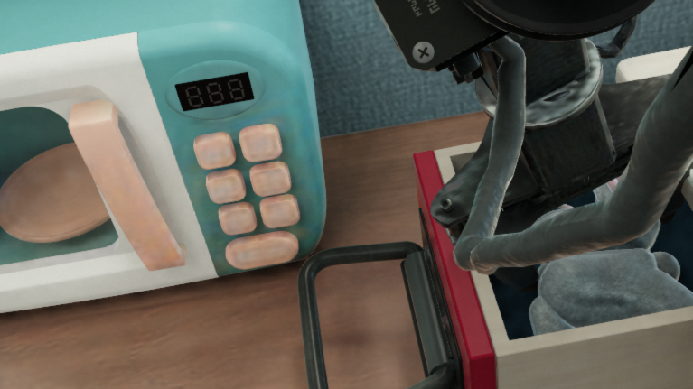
From the look of it, the point at (650,151) is 9.5 centimetres from the camera.
The 3D distance between the point at (650,151) and the point at (205,96) comes to 28.9 centimetres.
Going straight from the point at (410,167) to the point at (295,206) covers 10.8 centimetres.
Along the camera's viewing axis, the point at (24,349) is 43.7 centimetres out.
From the viewpoint of this photo, the point at (295,206) is 41.1 centimetres away.
As the crow flies, the point at (24,349) to the point at (506,25) is 36.5 centimetres.
The z-distance from the camera to the point at (410,167) is 49.7 centimetres.
